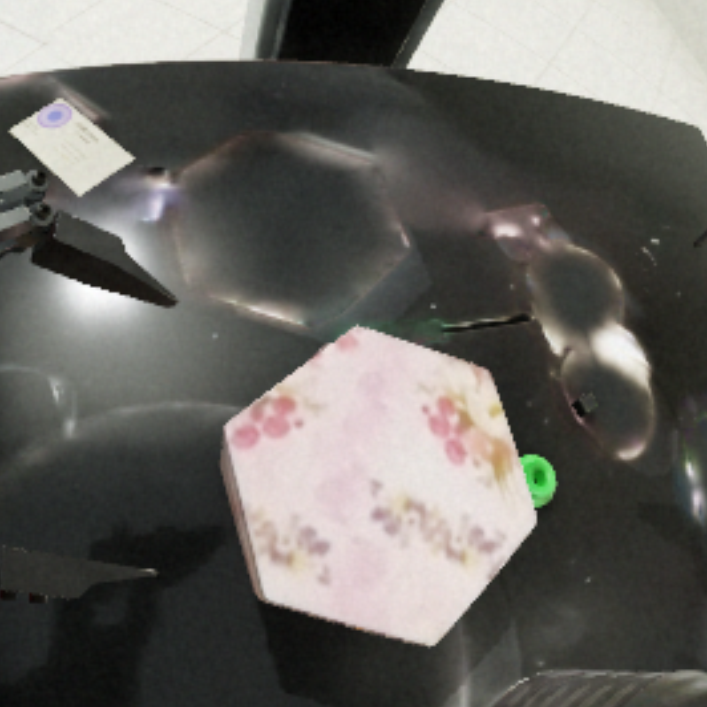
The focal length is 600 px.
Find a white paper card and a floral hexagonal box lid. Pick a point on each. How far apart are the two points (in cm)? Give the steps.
White paper card: at (70, 160), depth ≈ 38.1 cm
Floral hexagonal box lid: at (397, 437), depth ≈ 27.1 cm
Difference across the image ≈ 27.2 cm
Depth difference = 38.1 - 27.1 = 11.0 cm
Total distance = sqrt(difference across the image^2 + depth difference^2) = sqrt(27.2^2 + 11.0^2) = 29.3 cm
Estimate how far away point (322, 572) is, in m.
0.248
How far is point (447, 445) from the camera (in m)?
0.273
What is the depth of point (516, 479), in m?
0.273
